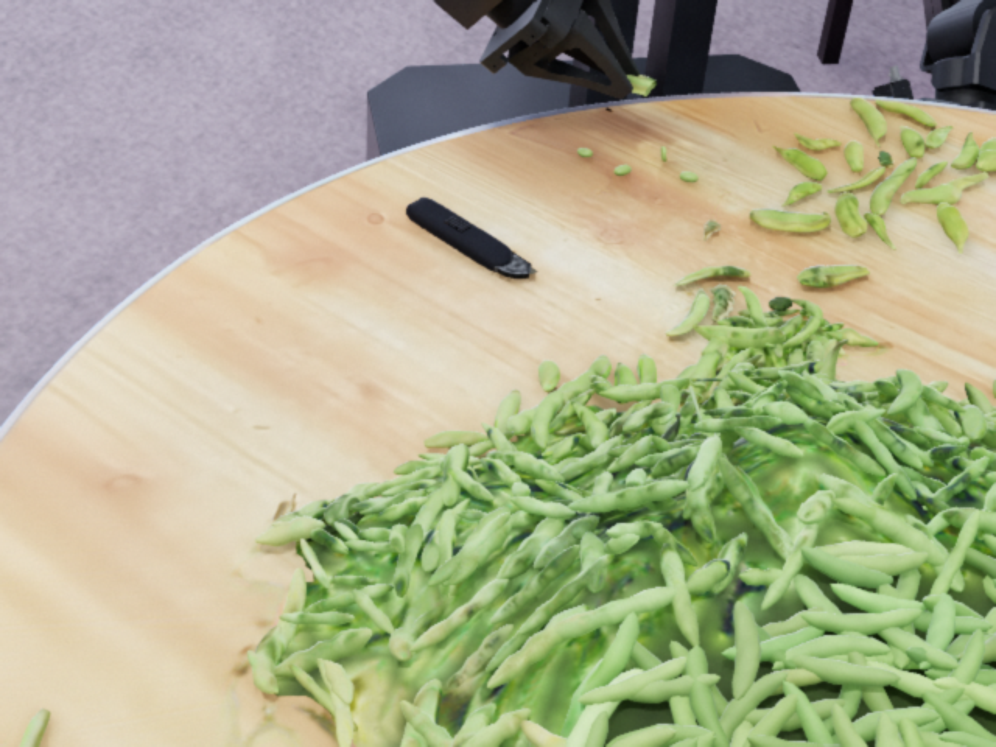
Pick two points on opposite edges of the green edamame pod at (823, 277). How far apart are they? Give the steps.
Real size ≈ 2.9 cm
Edges: (796, 277), (839, 277)
Size in pixels = 839 − 796 = 43 px
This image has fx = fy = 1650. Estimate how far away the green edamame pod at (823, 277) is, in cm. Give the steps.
Distance = focal length × real size / size in pixels = 1650 × 2.9 / 43 = 111.3 cm
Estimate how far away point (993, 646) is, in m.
0.768
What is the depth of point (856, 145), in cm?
124.9
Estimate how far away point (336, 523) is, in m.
0.910
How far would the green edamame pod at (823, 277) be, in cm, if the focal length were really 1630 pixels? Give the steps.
Distance = focal length × real size / size in pixels = 1630 × 2.9 / 43 = 109.9 cm
